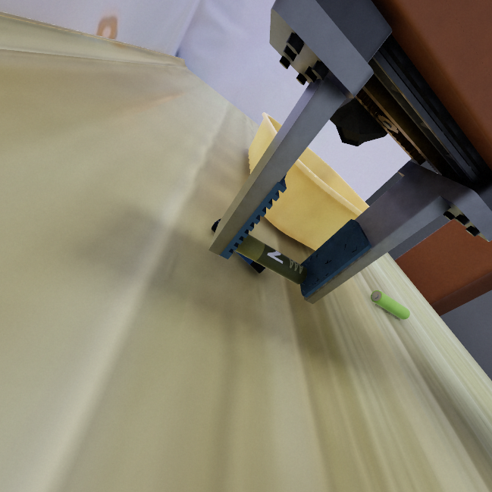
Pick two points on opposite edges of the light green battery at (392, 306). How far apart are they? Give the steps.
True span ≈ 5.1 cm
Edges: (372, 293), (408, 317)
Span in the image = √((408 − 372)² + (317 − 293)²) = 43 px
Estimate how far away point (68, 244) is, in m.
0.078
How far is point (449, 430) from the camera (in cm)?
14.6
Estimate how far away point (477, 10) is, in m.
0.041
